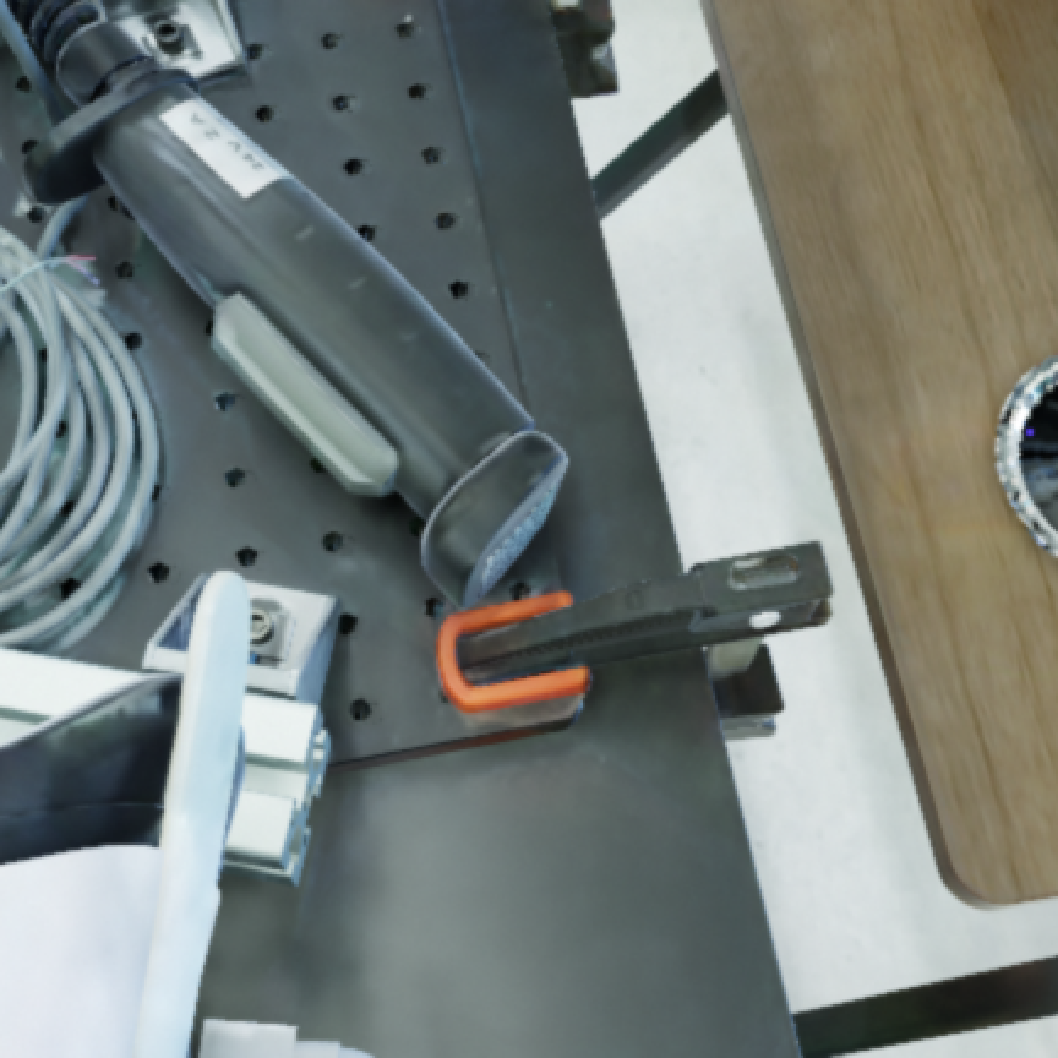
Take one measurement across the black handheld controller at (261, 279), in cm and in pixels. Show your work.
Physical size ≈ 4.8 cm
Edges: (213, 330), (330, 209)
Size in the image = √((330 − 213)² + (330 − 209)²) = 168 px
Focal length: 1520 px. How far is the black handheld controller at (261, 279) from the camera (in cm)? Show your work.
Depth = focal length × physical size / size in the image = 1520 × 4.8 / 168 = 43.4 cm
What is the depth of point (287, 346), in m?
0.414
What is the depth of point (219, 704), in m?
0.293
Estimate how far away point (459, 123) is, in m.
0.495
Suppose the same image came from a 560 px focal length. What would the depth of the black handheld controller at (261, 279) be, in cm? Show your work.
Depth = focal length × physical size / size in the image = 560 × 4.8 / 168 = 16.0 cm
